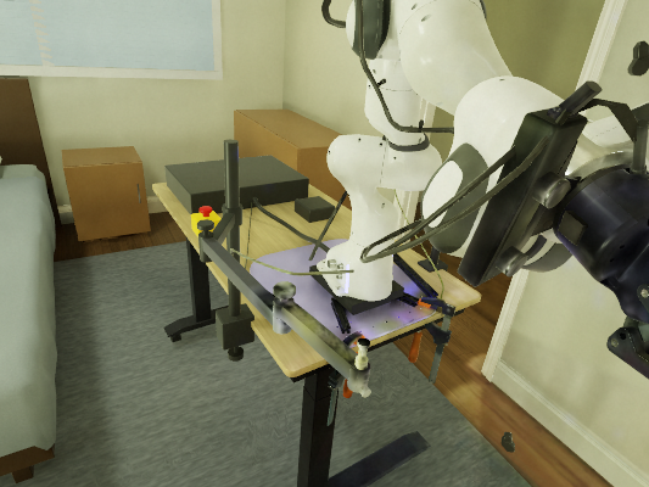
true distance the point at x=361, y=195 to the point at x=29, y=274 - 134.8 cm.
the point at x=361, y=195 depth (from camera) - 94.1 cm.
distance from camera to the point at x=606, y=214 - 27.4 cm.
camera range to the point at x=572, y=140 - 25.5 cm.
range to the point at x=492, y=123 - 37.5 cm.
more remote of the point at x=538, y=356 and the point at x=184, y=482 - The point at x=538, y=356.
dist the point at x=184, y=482 to the point at x=572, y=140 - 162.7 cm.
